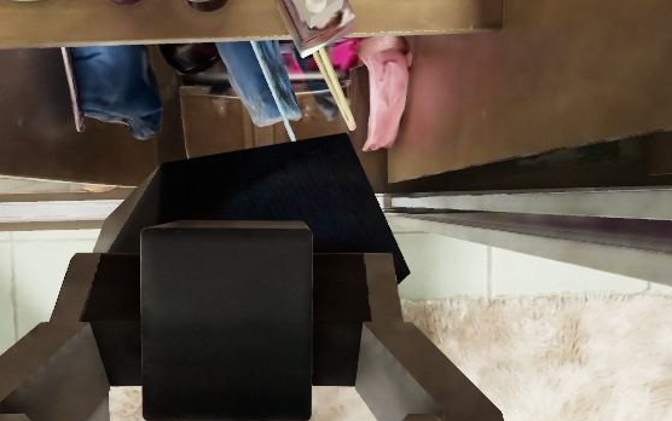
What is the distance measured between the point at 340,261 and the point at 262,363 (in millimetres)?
22

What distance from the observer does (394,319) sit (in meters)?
0.10

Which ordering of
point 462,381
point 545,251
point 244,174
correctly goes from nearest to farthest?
1. point 462,381
2. point 244,174
3. point 545,251

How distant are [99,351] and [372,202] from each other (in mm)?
64

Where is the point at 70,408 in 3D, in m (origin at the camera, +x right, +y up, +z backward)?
(-0.042, -0.031, -0.102)

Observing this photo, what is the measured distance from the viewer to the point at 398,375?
0.321 ft

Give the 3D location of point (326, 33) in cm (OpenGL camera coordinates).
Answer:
(-0.8, 15.6, -59.6)

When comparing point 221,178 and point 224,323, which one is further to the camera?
point 221,178

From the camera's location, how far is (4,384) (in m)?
0.09

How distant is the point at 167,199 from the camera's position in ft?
0.48

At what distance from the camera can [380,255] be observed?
0.373 feet

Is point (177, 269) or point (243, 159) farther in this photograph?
point (243, 159)

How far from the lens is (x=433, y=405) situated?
3.61 inches

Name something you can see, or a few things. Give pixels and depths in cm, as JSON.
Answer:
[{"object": "jeans", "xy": [105, 70], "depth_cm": 85.7}, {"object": "yellow hanger", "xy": [323, 68], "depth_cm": 82.2}, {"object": "square bottle", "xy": [324, 32], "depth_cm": 59.0}]

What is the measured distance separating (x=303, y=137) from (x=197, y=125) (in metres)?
0.20

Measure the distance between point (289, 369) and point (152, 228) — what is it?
0.03m

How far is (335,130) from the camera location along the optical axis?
1273 millimetres

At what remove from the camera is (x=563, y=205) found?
1.671ft
